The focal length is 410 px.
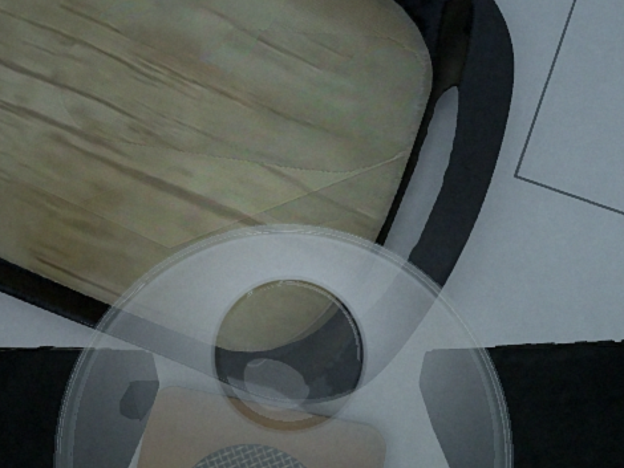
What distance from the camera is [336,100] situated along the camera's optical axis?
10.75 inches

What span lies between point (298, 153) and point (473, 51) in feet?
0.375

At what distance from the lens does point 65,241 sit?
0.835 feet

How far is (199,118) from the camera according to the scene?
0.877 ft

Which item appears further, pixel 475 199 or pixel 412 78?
pixel 412 78

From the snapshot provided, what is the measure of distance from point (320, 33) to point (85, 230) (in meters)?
0.196

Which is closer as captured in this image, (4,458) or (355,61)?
(4,458)

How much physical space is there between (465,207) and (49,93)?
26.4 centimetres

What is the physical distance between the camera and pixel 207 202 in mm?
262

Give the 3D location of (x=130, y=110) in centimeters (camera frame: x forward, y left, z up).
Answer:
(26.6, 11.6, 7.8)

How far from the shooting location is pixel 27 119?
262 mm

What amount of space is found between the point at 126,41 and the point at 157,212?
11.3 cm

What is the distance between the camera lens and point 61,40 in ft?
0.881

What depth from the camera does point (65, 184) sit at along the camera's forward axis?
0.258 meters

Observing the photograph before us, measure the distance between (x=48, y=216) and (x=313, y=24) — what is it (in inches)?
8.25

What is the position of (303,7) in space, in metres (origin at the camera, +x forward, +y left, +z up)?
(0.279, 0.006, 0.146)

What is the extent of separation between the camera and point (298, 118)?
27.0 cm

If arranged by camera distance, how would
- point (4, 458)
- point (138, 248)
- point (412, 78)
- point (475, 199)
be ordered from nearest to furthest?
point (4, 458) < point (475, 199) < point (138, 248) < point (412, 78)

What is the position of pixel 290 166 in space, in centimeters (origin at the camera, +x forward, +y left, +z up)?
(26.7, 1.4, 4.3)

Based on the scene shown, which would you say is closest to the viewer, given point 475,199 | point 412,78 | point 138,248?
point 475,199

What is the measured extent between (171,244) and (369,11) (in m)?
0.197

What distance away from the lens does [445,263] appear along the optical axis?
225mm
